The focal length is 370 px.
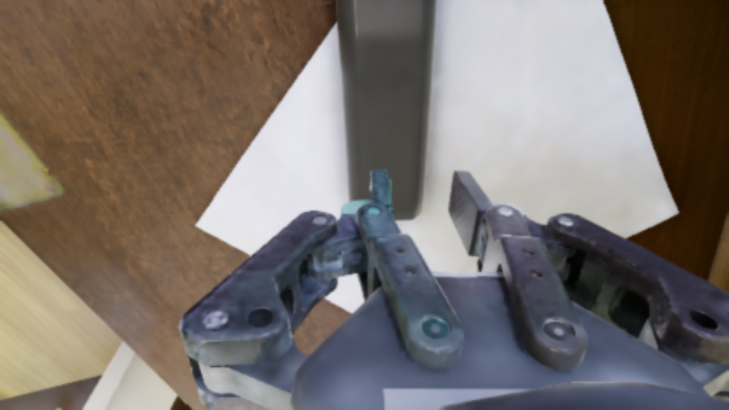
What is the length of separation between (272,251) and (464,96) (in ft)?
0.595

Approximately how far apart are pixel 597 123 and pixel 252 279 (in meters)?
0.256

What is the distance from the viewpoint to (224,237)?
296mm

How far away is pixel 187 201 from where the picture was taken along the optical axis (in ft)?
0.920

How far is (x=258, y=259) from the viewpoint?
0.333 feet

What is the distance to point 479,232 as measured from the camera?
0.460 ft

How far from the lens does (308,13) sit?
213 mm

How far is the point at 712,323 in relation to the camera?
0.279 feet

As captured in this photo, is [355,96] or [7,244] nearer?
[355,96]

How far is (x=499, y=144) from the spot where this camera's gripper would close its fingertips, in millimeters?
114

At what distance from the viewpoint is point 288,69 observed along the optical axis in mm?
230

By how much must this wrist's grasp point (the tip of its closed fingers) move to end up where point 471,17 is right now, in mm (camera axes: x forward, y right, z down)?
(41, 37, -100)

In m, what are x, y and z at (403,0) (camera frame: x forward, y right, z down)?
(0.191, 0.020, -0.104)

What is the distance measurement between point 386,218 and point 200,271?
0.823 ft

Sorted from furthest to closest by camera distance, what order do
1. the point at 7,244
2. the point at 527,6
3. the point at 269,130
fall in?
the point at 7,244, the point at 269,130, the point at 527,6

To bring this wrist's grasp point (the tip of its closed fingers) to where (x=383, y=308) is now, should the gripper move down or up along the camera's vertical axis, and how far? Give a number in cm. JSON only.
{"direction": "down", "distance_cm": 3.2}

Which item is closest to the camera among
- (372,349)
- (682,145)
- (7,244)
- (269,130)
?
(372,349)

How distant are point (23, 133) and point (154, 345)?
0.734ft

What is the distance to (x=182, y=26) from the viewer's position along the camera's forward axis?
8.50 inches

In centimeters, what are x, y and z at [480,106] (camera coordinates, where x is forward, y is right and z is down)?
(24.3, 7.5, -6.4)

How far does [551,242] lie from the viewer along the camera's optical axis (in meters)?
0.123

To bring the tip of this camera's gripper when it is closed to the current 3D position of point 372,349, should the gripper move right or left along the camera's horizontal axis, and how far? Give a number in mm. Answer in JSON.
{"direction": "left", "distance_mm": 23}

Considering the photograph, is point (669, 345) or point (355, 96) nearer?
point (669, 345)

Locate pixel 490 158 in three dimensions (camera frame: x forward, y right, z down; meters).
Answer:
(0.264, 0.089, -0.033)

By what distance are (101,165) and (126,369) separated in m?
1.415

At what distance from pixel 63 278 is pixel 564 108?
417 millimetres

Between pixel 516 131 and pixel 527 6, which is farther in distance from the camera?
pixel 516 131
